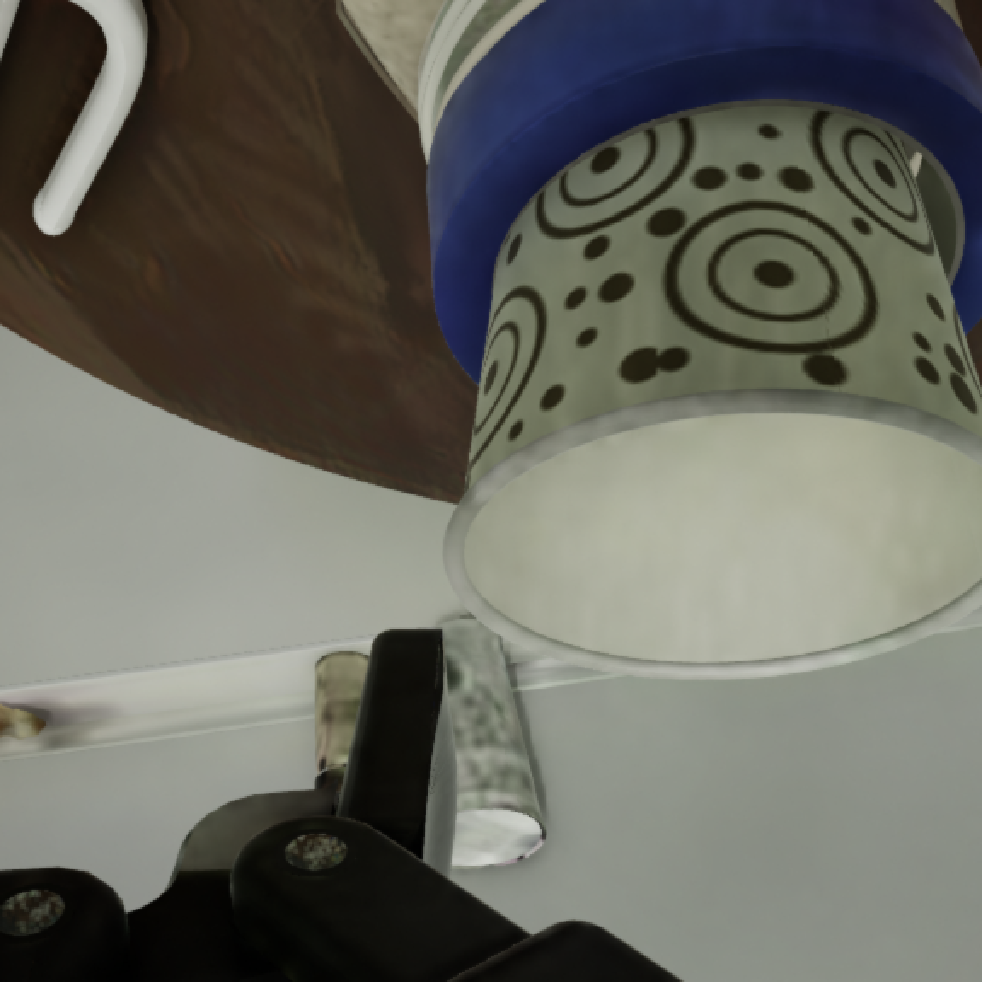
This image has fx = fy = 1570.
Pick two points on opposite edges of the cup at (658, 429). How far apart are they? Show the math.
Real span ~ 7.5 cm
Edge pixels: (460, 501), (959, 321)
Span in the image = sqrt((959 - 460)**2 + (501 - 321)**2) = 530 px
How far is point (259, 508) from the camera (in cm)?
117.7
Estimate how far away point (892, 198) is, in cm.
23.3
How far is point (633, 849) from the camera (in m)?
1.061
